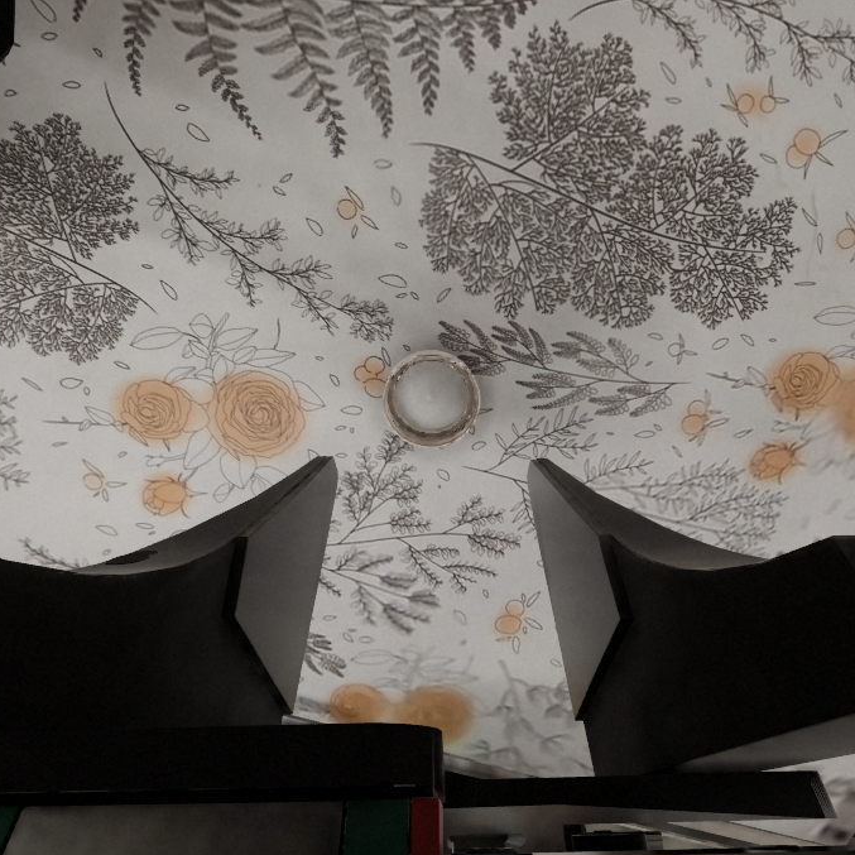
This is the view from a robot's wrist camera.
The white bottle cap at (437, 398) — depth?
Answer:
Approx. 20.1cm.
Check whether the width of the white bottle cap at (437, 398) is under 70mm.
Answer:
Yep.
